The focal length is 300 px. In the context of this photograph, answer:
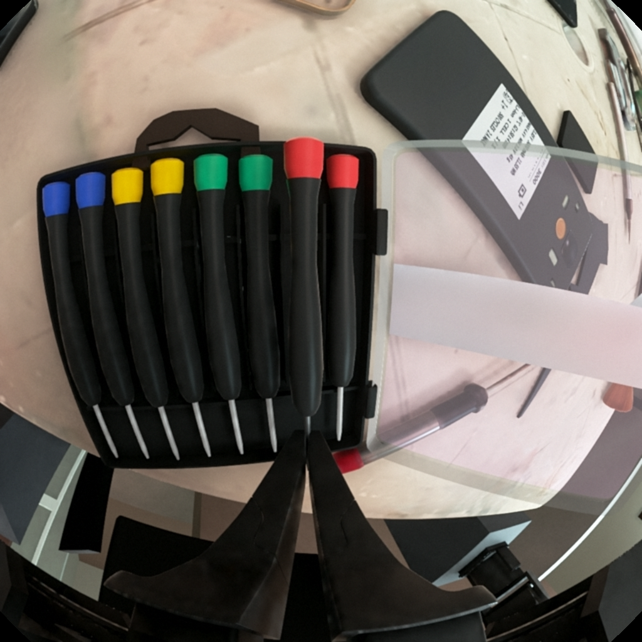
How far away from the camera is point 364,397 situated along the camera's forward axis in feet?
0.380

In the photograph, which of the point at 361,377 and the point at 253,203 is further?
the point at 361,377

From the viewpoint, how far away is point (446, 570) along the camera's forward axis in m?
0.272

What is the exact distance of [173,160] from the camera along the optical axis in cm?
7.2

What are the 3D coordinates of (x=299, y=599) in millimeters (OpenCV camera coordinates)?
(-29, 372, 274)

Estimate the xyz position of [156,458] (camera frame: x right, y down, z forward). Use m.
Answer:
(-0.072, 0.061, 0.108)

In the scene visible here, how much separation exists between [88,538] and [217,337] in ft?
1.028

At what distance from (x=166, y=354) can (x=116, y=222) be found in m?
0.050

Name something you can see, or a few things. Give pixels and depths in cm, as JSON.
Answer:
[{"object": "red ended small screwdriver", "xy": [340, 368], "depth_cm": 10.6}, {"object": "small black screwdriver", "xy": [309, 342], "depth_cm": 8.2}, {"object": "yellow ended small screwdriver", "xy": [167, 207], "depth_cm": 7.6}, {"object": "blue ended small screwdriver", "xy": [87, 181], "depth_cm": 6.4}]

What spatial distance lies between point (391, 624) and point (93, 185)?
12.6cm

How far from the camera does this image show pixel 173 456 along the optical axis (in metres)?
0.111

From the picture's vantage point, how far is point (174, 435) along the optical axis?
109 mm

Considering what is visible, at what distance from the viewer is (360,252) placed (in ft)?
0.343

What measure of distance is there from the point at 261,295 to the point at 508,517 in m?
0.453

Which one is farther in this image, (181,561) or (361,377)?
(181,561)

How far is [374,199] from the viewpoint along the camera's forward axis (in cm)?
9.2

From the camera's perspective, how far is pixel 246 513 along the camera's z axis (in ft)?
0.206

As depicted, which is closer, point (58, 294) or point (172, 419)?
point (58, 294)
